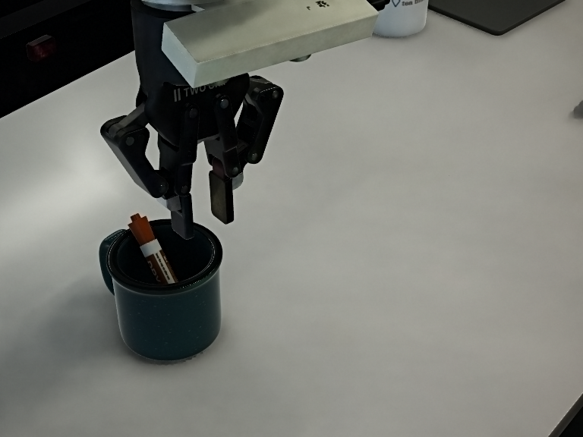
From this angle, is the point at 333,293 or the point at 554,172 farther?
the point at 554,172

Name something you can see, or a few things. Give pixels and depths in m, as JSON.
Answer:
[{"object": "marker", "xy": [155, 259], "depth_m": 0.914}]

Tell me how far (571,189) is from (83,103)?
620 millimetres

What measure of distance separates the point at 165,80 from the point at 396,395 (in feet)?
1.274

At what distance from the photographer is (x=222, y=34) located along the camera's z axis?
0.570m

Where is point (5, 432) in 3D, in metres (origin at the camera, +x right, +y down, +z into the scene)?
(-0.243, 0.182, 0.854)

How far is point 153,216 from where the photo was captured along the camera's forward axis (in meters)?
1.101

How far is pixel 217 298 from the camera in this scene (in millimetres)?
917

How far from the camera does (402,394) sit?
0.890m

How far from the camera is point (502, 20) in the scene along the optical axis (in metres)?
1.476

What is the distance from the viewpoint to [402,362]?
36.31 inches

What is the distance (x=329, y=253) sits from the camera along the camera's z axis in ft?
3.445

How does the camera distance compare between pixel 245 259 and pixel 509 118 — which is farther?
pixel 509 118

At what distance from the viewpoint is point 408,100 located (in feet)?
4.286

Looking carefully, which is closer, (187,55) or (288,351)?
(187,55)

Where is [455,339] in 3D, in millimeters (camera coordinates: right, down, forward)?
(154, 114, 947)

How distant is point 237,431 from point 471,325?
0.838ft

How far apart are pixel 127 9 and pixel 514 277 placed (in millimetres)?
1118
